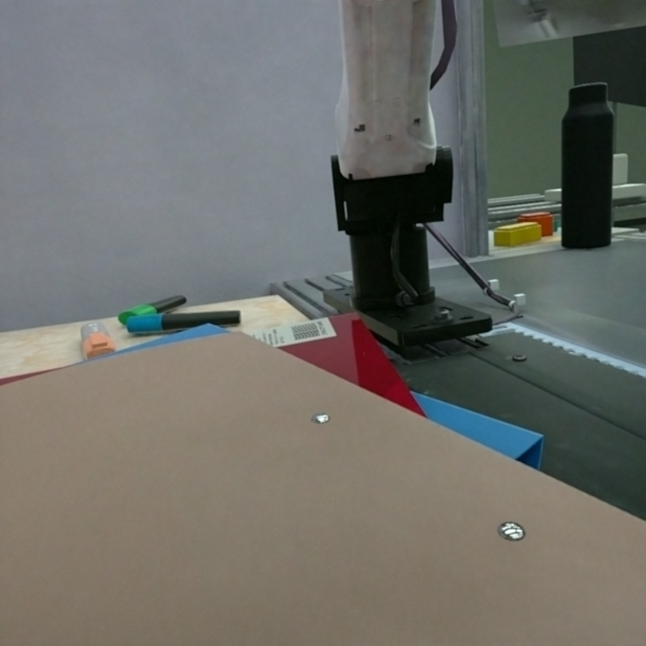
the yellow toy brick at pixel 513,237 to the black flask at pixel 591,105 dist (cm) ... 21.1
depth of the yellow toy brick at pixel 513,237 (cm) ... 88.6
range to the black flask at pixel 591,105 (cm) ... 75.3
distant one of the spot at 448,473, the spot at 30,419 ... spot at 30,419
distance camera to the spot at 601,527 (cm) ... 14.7
depth reading for the spot at 4,552 (cm) ... 15.7
